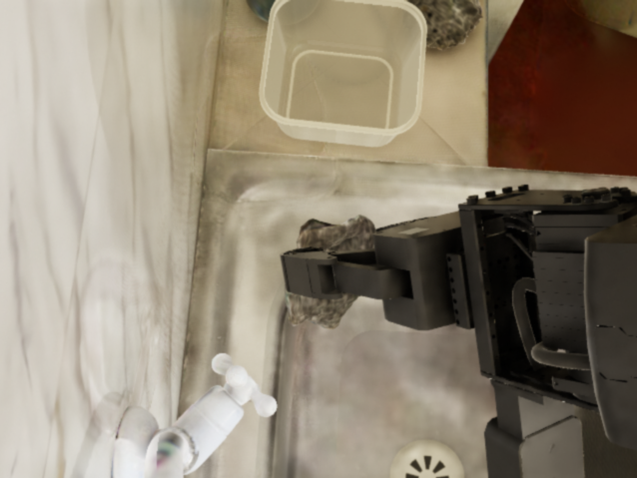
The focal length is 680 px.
Q: Need depth of the translucent plastic container located at (365, 86) from the camera. Report lengths in m.
A: 0.69 m
Q: Need depth of the white tap spout located at (172, 443) from the camera. Report lengths in m.
A: 0.34 m
Q: Need depth of the white tap handle located at (241, 386) from the camera. Report lengths in m.
A: 0.40 m
Q: Need depth of point (181, 135) from the camera. Report lengths in m.
A: 0.52 m
